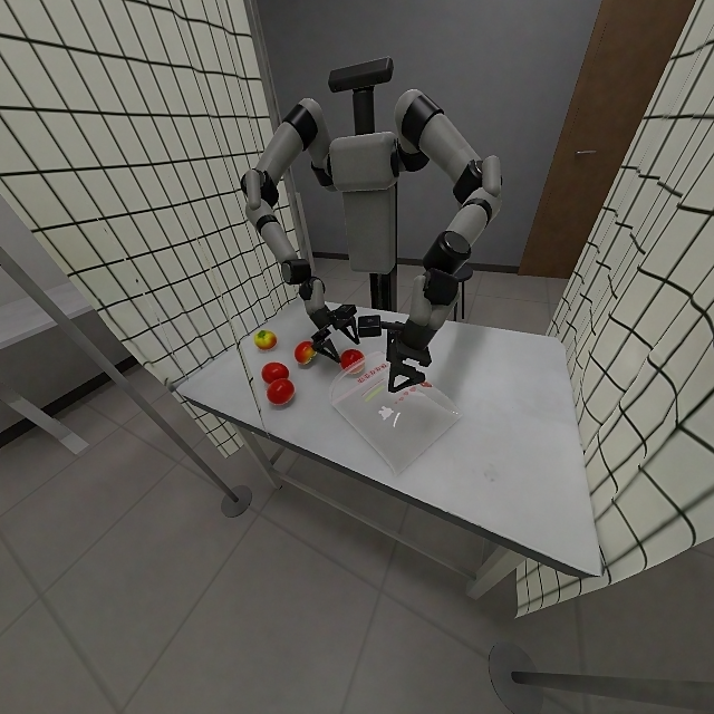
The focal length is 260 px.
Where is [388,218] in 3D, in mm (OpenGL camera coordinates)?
(106, 464, -859)

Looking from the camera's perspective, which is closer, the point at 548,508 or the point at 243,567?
the point at 548,508

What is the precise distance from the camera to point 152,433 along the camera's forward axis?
1.582m

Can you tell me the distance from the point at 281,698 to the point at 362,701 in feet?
0.789

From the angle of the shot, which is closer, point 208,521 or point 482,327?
point 482,327

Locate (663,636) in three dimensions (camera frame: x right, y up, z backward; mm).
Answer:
(939, -857, -788)

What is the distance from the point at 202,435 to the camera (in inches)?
60.35

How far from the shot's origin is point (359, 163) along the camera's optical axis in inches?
29.86

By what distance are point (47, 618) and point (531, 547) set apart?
1678 millimetres

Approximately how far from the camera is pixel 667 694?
0.320 m

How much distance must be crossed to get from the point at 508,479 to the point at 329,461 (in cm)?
34.8

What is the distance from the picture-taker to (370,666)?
79.8 centimetres

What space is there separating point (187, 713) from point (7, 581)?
0.997m

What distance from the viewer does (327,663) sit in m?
0.812

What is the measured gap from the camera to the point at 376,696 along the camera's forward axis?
2.474 feet

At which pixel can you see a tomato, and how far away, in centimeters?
[285, 393], 64.5 centimeters

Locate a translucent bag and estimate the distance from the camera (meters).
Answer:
[395, 431], 0.506 meters

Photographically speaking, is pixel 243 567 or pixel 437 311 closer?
pixel 437 311

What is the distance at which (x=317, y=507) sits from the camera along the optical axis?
1167mm
